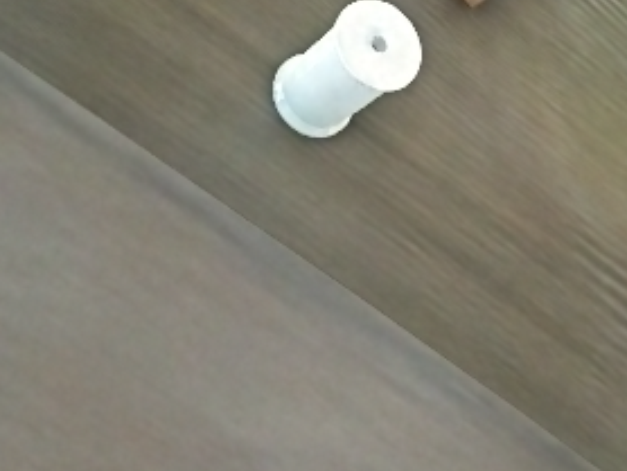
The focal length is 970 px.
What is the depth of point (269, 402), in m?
0.163
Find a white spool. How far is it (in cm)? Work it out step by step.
Location: (346, 82)
Edges: (323, 36), (369, 103)
Span in the image = √((369 − 323)² + (103 − 36)²) = 81 px
Physical span ≈ 2.5 cm
Distance from the camera = focal length × physical span ÷ span in the image = 970 × 2.5 ÷ 81 = 29.9 cm
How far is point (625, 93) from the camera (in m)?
0.407
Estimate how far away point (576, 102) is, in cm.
39.2
